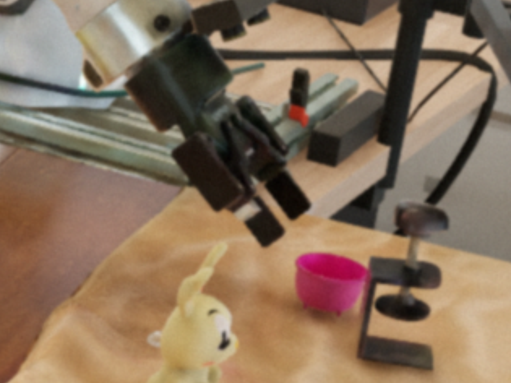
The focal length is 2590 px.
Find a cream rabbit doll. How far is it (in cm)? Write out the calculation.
Location: (190, 369)
Edges: (167, 322), (233, 353)
Span in pixels = √((233 - 167)² + (353 - 322)²) = 73 px
Real span ≈ 5.1 cm
Distance = focal length × real span / span in pixels = 2590 × 5.1 / 73 = 180.9 cm
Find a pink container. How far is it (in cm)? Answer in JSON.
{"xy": [323, 278], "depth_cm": 206.1}
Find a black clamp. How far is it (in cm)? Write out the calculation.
Location: (414, 215)
Edges: (365, 278), (437, 287)
Span in pixels = √((437 - 365)² + (287 - 278)²) = 73 px
Real span ≈ 5.7 cm
Distance = focal length × real span / span in pixels = 2590 × 5.7 / 73 = 202.2 cm
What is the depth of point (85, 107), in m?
2.48
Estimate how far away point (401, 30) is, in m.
2.67
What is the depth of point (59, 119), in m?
2.44
